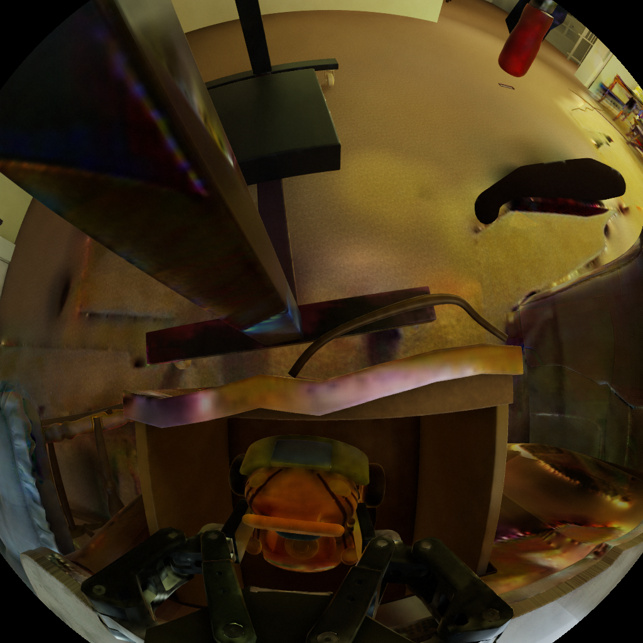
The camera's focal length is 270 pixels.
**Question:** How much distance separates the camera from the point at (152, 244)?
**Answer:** It's 125mm away.

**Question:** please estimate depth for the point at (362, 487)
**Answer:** Close to 143mm.

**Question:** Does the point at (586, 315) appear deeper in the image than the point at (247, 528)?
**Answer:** Yes

